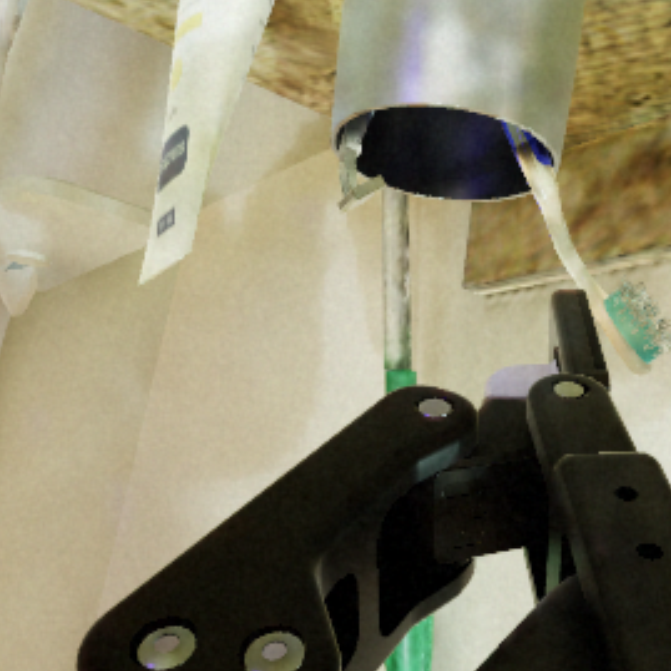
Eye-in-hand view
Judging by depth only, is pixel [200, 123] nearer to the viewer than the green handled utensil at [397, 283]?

Yes

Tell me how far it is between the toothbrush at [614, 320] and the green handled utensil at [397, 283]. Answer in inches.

11.5

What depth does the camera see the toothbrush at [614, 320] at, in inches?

10.1

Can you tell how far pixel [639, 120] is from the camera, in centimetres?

45.3

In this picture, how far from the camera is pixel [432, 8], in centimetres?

25.3

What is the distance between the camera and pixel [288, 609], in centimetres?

8.6

